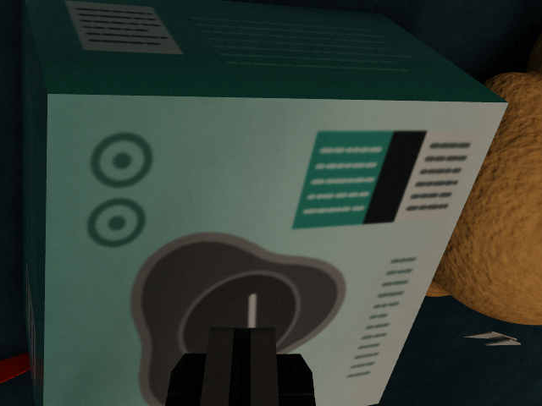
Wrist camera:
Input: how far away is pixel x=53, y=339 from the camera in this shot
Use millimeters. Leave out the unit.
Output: 221
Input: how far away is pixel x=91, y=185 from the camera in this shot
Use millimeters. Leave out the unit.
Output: 192
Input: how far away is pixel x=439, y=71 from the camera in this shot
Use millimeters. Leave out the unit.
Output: 251
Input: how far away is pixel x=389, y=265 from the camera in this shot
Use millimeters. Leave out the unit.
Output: 265
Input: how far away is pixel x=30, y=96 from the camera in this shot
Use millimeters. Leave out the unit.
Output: 223
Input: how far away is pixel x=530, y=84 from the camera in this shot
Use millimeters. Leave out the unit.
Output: 305
